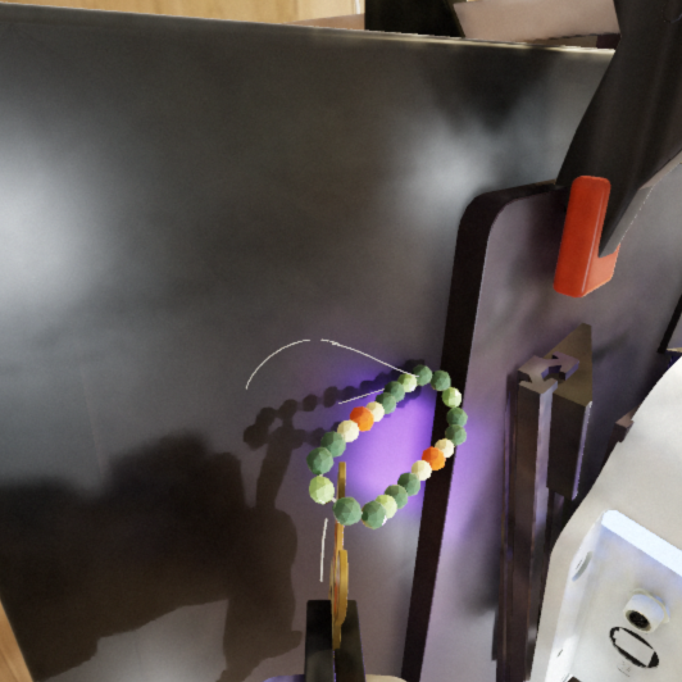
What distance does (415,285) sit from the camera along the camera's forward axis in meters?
0.174

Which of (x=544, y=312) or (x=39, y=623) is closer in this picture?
(x=39, y=623)

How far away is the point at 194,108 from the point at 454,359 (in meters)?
0.122

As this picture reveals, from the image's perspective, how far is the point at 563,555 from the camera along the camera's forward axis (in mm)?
243

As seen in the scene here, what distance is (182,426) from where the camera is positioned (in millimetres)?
130

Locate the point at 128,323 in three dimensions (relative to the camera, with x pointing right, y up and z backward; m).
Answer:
(-0.045, 0.003, -0.113)

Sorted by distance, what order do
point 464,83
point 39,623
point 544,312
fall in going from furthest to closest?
point 544,312
point 464,83
point 39,623

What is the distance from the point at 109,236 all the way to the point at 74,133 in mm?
18

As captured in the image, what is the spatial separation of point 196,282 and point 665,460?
221mm

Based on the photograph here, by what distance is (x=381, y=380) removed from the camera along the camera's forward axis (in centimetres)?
17.9

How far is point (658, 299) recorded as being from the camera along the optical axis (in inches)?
11.83

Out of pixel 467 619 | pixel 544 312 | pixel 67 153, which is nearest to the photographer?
pixel 67 153

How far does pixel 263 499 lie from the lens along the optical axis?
159 mm

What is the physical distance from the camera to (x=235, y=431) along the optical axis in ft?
0.468

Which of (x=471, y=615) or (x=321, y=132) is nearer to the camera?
(x=321, y=132)

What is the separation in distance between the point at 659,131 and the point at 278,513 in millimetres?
162

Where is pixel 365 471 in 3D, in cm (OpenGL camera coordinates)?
(0.9, -4.6, -19.1)

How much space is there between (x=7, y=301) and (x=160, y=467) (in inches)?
2.11

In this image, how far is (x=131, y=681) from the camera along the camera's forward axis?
0.482ft

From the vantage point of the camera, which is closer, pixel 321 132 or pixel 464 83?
pixel 321 132

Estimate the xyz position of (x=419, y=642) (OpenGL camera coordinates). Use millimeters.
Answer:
(38, -147, -257)

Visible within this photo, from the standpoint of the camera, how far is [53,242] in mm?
98

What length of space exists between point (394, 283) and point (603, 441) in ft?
0.740
